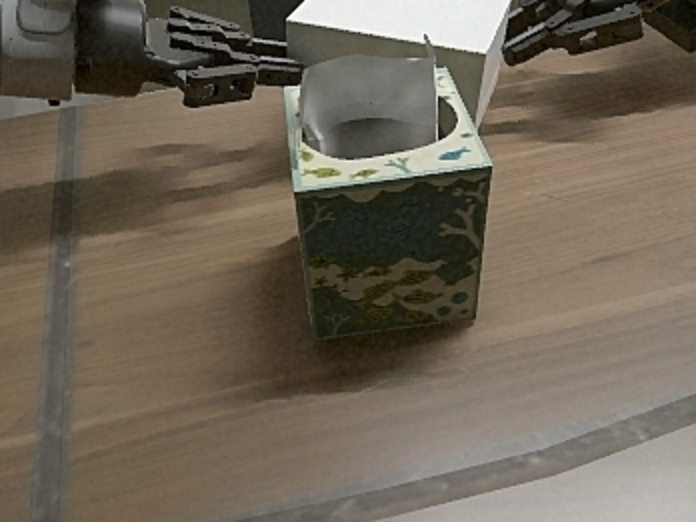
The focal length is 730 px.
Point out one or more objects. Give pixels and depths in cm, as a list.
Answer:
- teal tissue box (357, 235): 42.6 cm

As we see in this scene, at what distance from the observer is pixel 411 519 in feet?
1.309

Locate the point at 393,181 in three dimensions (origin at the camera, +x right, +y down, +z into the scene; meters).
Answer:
(0.025, -0.045, 0.401)

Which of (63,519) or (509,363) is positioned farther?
(509,363)

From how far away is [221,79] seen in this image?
516 mm

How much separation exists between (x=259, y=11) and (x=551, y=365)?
662 mm

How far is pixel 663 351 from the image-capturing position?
468 millimetres

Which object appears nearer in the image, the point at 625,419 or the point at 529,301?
the point at 625,419

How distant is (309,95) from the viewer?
0.424 meters

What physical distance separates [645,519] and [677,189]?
285mm

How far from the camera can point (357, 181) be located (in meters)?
0.400

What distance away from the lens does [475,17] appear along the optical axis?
0.566m

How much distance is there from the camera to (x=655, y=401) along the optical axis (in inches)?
17.42

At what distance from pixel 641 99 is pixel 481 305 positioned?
0.303 m

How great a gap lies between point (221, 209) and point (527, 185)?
24.9 centimetres

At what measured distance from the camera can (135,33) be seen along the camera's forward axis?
50.4 cm

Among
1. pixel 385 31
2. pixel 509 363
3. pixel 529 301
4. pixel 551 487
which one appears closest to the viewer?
pixel 551 487

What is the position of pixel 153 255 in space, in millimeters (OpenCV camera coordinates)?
(-150, -5, 557)
